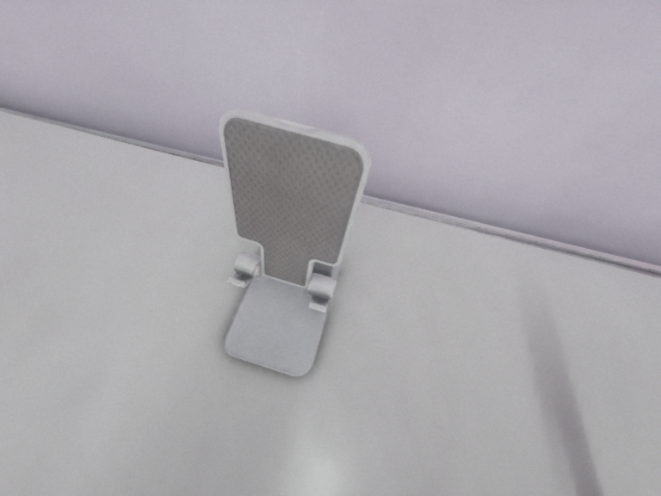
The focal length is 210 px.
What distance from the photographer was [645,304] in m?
0.199

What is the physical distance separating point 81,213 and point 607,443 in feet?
1.496

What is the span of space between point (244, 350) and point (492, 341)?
0.637ft

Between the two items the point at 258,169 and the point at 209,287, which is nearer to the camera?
the point at 258,169

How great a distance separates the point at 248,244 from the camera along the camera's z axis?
0.193m

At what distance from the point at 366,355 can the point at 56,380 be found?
20.9 centimetres

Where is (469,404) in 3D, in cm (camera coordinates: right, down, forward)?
(10.0, 11.2, 15.3)

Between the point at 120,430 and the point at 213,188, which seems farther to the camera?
the point at 213,188

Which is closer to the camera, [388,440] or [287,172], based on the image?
[287,172]

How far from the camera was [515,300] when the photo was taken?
0.190 m

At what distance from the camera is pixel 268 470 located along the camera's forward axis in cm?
13.0

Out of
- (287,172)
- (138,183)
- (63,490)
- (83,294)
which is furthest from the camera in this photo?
(138,183)

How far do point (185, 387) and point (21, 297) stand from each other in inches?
5.80

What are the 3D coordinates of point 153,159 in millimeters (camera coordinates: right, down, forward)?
(-189, -94, 228)

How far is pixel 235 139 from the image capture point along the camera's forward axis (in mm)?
88

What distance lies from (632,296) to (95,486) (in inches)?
17.18

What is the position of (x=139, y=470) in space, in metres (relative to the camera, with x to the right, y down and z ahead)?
(-0.112, 0.131, 0.125)

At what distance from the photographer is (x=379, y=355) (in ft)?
0.533

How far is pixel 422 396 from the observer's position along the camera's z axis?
0.501ft

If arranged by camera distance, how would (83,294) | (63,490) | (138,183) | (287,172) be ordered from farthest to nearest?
(138,183)
(83,294)
(63,490)
(287,172)

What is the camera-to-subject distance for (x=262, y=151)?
3.51 inches

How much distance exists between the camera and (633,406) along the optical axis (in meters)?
0.161
